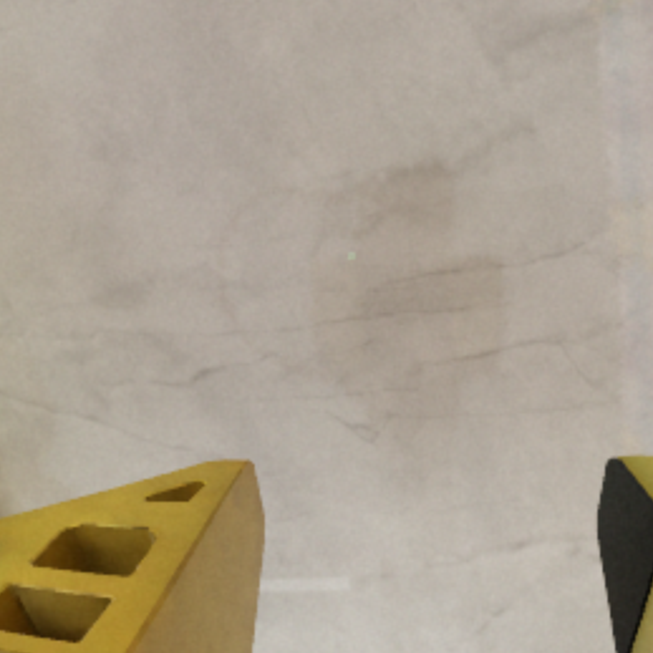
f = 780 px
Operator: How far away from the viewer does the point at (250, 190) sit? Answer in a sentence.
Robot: From the viewpoint of this photo, the point at (250, 190) is 23.1 centimeters away.
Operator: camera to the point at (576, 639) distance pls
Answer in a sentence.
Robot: The z-distance from the camera to the point at (576, 639) is 24.6 centimeters.
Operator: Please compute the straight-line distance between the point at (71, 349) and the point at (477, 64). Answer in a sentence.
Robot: Going straight from the point at (71, 349) to the point at (477, 64) covers 15.5 centimeters.
